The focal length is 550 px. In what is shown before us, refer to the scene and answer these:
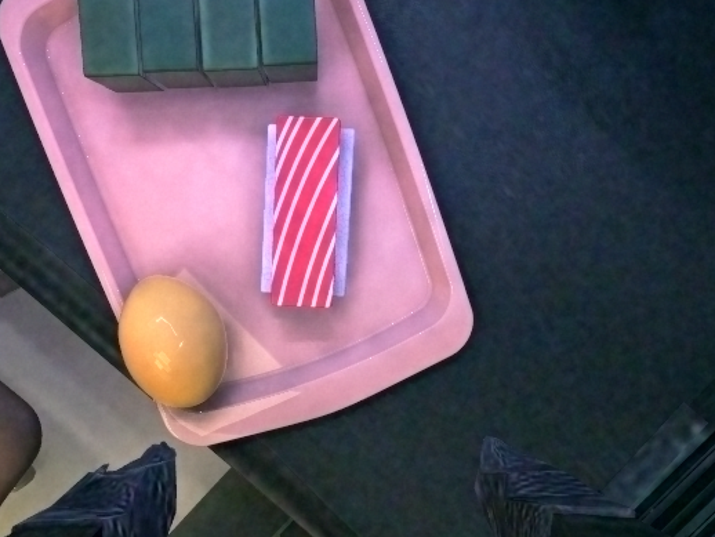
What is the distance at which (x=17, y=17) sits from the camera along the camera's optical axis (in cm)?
22.0

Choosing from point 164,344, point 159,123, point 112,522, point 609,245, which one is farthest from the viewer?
point 609,245

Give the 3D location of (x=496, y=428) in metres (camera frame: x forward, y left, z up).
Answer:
(0.276, -0.066, -0.077)

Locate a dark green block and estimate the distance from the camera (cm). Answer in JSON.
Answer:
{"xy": [291, 28], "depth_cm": 20.4}

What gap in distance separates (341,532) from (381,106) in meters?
0.205

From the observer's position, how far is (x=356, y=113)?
0.247m

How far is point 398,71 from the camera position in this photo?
24.8 cm

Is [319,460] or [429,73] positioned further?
[319,460]

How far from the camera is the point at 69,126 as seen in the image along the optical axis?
0.773 feet

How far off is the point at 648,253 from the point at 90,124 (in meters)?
0.263

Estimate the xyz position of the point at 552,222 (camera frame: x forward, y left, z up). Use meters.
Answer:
(0.264, -0.090, 0.022)

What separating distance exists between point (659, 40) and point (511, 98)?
2.78 inches

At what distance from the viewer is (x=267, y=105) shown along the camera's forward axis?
9.58 inches

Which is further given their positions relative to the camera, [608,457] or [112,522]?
[608,457]

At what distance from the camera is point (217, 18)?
201 millimetres

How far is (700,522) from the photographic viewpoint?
27.4 centimetres

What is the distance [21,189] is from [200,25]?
117 mm

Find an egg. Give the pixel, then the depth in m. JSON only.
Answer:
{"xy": [162, 338], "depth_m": 0.212}

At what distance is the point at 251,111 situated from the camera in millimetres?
243
